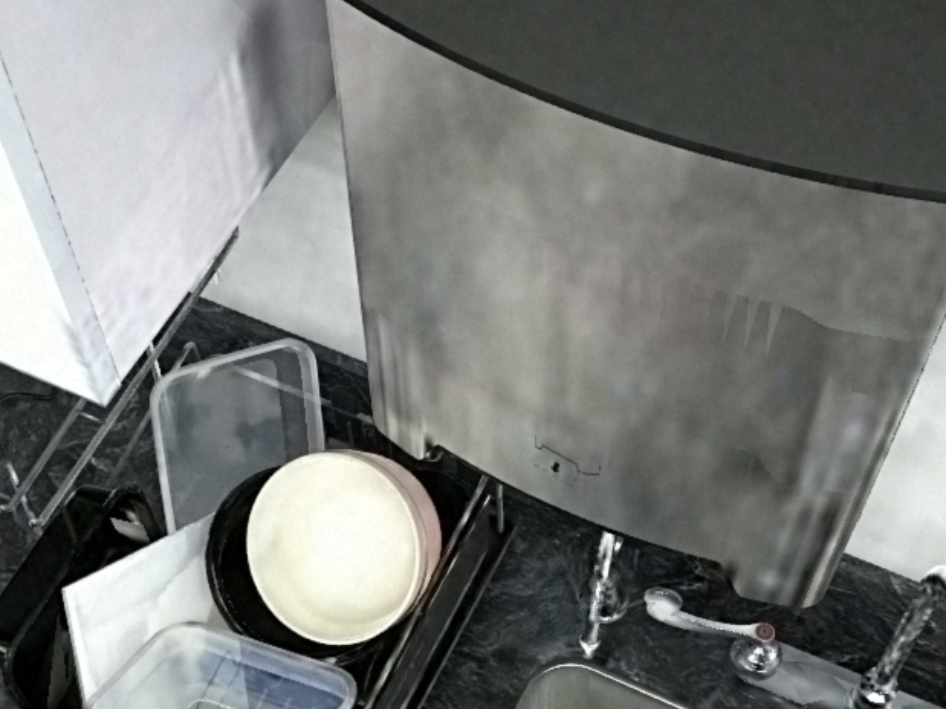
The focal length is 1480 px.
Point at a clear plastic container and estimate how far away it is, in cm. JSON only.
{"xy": [185, 702], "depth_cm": 118.3}
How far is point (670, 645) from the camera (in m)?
1.30
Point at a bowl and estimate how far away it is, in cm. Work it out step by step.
Location: (304, 543)
Edge pixels: (335, 452), (335, 644)
Apparent size = 644 - 452 = 192 px
Physical size ≈ 15.0 cm
Distance = focal length · physical size / apparent size = 1480 · 15.0 / 192 = 115.6 cm
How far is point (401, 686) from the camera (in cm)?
117.7
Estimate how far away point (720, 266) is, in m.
0.70
